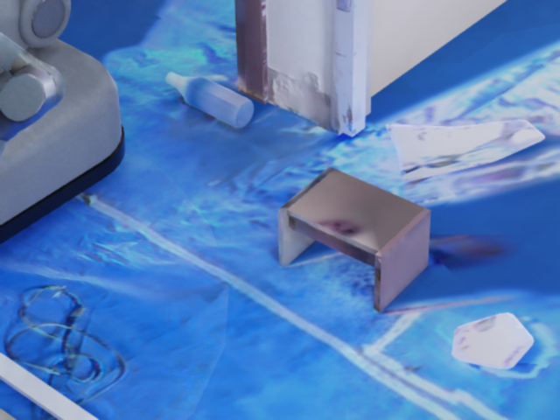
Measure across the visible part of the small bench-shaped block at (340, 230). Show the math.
Physical size: about 33.4 cm
Opposite edges: (284, 204), (423, 270)
Size in the image = sqrt((423 - 284)^2 + (270 - 204)^2) = 154 px
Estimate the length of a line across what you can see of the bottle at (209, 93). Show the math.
Physical size: about 7.4 cm
Opposite edges: (202, 110), (215, 83)
Size in the image = sqrt((215 - 202)^2 + (110 - 83)^2) = 30 px
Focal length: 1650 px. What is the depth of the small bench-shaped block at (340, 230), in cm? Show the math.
Depth = focal length * physical size / size in the image = 1650 * 33.4 / 154 = 357.9 cm
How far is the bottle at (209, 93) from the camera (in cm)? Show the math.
Depth = focal length * physical size / size in the image = 1650 * 7.4 / 30 = 407.0 cm
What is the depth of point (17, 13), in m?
3.631
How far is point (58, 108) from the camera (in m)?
3.614
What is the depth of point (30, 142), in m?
3.546
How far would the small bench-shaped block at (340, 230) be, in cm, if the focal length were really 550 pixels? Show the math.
Depth = focal length * physical size / size in the image = 550 * 33.4 / 154 = 119.3 cm
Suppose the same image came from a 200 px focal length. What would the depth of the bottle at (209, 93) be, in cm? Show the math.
Depth = focal length * physical size / size in the image = 200 * 7.4 / 30 = 49.3 cm
